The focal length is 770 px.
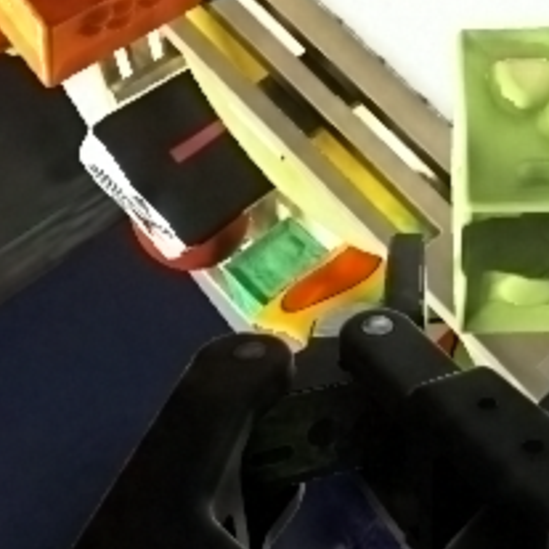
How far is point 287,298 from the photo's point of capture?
0.36 m

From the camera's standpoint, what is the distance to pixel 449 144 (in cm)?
27.2

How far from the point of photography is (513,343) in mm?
244

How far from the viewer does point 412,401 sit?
9.8 centimetres

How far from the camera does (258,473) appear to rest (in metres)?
0.12

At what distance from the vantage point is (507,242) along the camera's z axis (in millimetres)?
159

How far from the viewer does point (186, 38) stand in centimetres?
29.1

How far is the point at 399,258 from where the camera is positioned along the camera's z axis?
144 mm

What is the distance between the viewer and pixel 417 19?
0.823 ft
